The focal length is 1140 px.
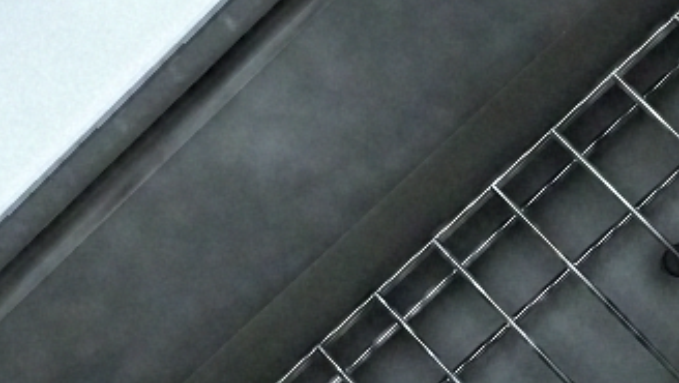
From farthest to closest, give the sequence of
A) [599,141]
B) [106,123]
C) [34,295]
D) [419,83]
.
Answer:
1. [599,141]
2. [419,83]
3. [34,295]
4. [106,123]

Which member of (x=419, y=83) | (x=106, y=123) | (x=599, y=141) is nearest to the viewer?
(x=106, y=123)

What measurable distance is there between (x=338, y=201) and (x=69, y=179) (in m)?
0.15

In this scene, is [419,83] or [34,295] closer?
[34,295]

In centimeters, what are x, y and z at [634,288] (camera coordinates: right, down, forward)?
(10.2, 3.4, 40.8)

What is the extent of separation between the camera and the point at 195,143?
0.719ft

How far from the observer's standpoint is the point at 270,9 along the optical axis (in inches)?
8.25

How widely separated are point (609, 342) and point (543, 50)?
4.16 inches

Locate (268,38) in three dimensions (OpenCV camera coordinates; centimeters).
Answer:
(-1.3, -2.8, 21.0)

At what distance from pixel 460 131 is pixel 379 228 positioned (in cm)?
4.3

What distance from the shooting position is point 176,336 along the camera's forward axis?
325mm

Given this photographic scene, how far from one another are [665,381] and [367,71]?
7.90 inches

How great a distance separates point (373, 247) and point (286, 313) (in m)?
0.04

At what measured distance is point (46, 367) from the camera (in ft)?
0.85

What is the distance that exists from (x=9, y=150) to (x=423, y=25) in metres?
0.11

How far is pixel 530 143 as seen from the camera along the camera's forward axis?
0.40m

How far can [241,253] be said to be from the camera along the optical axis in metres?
0.30

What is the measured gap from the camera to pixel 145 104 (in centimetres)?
19.8

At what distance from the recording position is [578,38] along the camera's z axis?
394mm

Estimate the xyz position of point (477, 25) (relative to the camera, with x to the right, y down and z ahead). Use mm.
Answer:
(35, -42, 299)

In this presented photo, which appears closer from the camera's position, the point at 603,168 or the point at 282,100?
the point at 282,100

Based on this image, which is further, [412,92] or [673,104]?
[673,104]

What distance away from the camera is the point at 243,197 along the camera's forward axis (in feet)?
0.88
